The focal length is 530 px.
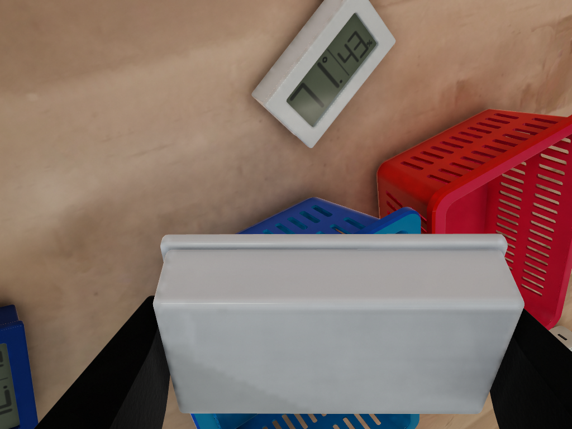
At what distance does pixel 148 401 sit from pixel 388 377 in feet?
0.129

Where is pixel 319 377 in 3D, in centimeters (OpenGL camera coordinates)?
(0.6, -2.8, -9.0)

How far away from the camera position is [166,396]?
0.094m

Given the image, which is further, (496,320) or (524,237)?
(524,237)

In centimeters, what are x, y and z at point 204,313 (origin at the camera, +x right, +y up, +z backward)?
(-1.2, -1.5, -8.0)

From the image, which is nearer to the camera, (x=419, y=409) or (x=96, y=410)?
(x=96, y=410)

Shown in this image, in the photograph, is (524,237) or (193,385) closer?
(193,385)

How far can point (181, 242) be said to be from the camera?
8.8cm

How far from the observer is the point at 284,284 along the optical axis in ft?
0.267

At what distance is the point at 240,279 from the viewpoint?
8.2 centimetres

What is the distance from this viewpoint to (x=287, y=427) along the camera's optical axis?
30.5 cm

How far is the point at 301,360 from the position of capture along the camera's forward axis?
8.7 cm

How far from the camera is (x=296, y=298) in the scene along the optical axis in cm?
7.9

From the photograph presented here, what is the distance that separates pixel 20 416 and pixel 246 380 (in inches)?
6.33

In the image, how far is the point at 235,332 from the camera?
8.2cm

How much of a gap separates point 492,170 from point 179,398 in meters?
0.180

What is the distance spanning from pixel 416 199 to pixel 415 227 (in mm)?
28
